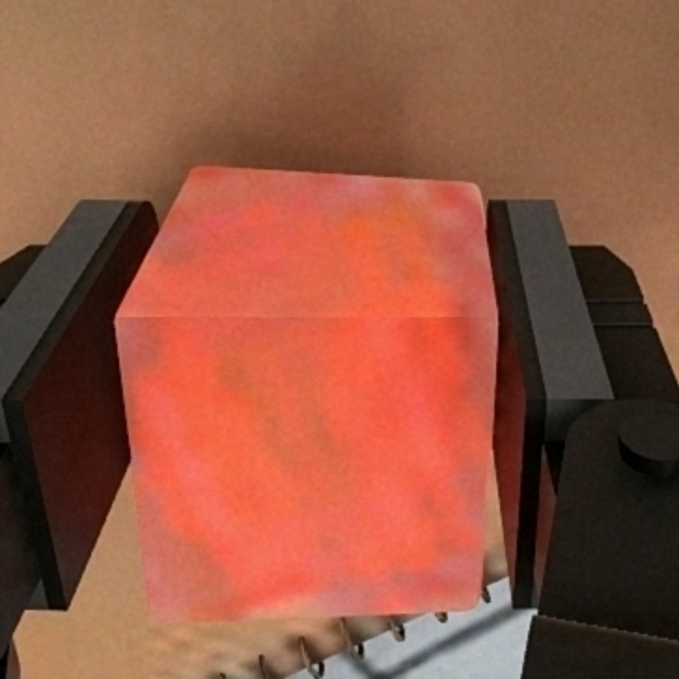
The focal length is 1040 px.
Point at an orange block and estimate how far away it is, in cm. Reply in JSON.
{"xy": [381, 411], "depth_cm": 10.3}
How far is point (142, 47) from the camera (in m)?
0.128
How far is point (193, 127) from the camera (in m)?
0.133
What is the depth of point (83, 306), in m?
0.090
